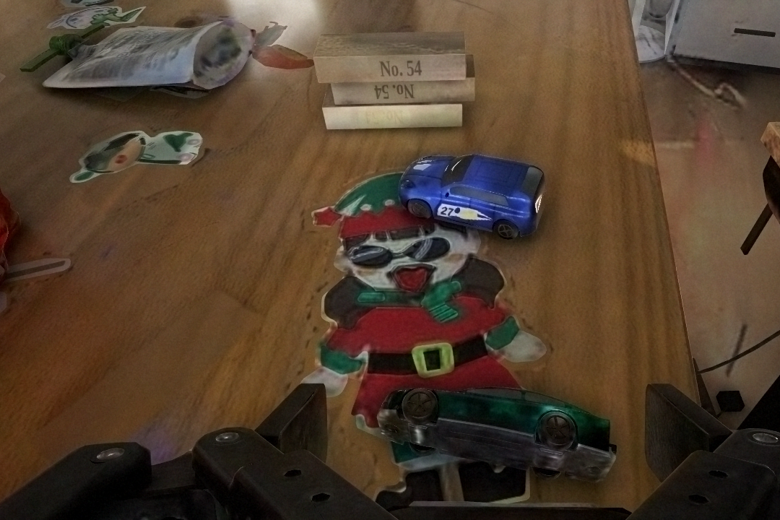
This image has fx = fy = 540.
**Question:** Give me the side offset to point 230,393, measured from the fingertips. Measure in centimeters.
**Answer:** 8.9 cm left

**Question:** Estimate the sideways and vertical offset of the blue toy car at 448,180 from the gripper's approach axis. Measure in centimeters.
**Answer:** 1.2 cm left and 7.1 cm up

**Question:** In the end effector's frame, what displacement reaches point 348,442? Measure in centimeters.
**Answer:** 4.4 cm left, 2.0 cm down and 2.0 cm forward

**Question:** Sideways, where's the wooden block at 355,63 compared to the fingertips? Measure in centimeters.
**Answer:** 5.9 cm left

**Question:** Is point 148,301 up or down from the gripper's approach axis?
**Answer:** Up

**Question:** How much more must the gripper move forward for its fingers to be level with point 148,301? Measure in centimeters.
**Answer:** 6.5 cm

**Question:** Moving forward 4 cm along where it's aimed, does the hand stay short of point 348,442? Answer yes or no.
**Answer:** No

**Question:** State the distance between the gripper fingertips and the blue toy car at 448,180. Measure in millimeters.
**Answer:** 111 mm

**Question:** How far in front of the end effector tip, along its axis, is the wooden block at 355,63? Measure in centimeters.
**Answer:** 12.2 cm

